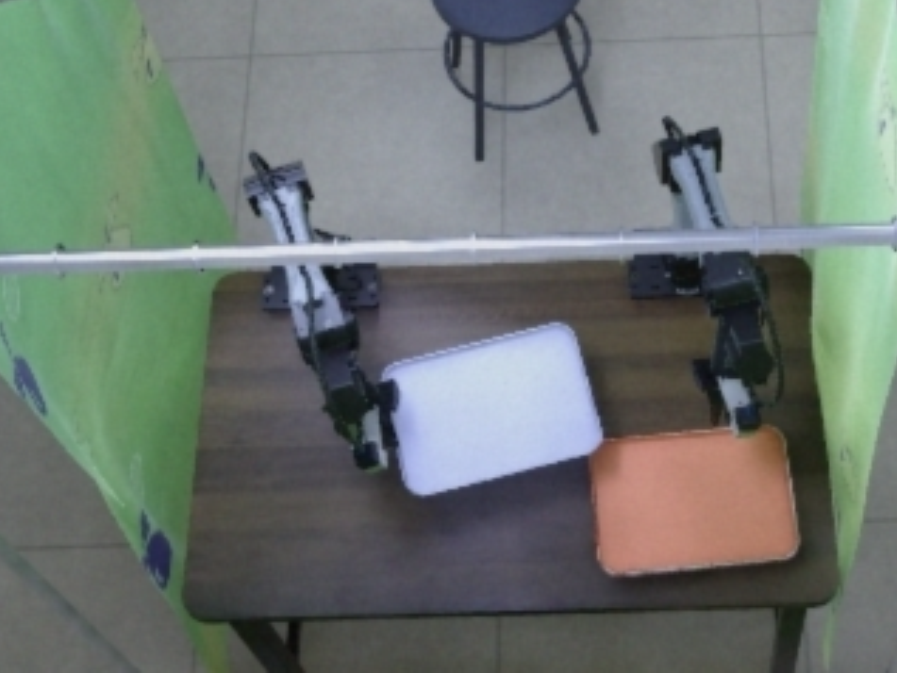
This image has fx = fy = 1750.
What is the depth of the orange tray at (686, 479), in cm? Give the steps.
True span ≈ 30.7 cm
Edges: (594, 507), (789, 489)
Apparent span = √((789 − 594)² + (507 − 489)²) = 196 px
Depth = focal length × true span ÷ apparent span = 1750 × 30.7 ÷ 196 = 274.1 cm
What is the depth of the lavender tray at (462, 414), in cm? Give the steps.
True span ≈ 30.3 cm
Edges: (396, 432), (588, 385)
Apparent span = √((588 − 396)² + (432 − 385)²) = 198 px
Depth = focal length × true span ÷ apparent span = 1750 × 30.3 ÷ 198 = 267.8 cm
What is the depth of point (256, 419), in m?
2.87
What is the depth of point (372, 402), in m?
2.58
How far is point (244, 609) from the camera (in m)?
2.72
